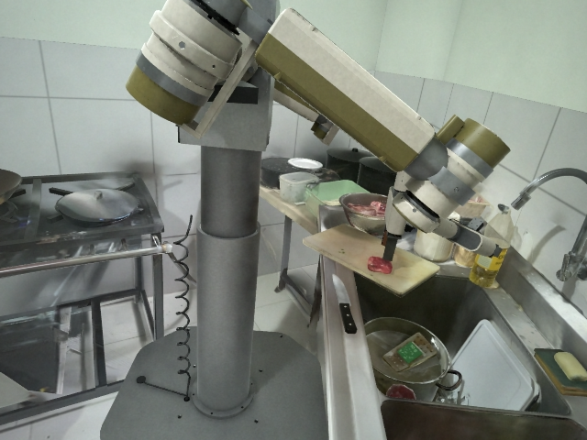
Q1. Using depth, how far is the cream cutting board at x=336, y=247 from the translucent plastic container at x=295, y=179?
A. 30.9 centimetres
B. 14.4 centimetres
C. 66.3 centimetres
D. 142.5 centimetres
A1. C.

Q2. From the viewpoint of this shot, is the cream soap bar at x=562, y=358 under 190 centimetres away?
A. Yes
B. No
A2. A.

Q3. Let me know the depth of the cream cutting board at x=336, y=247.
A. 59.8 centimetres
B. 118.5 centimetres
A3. B.

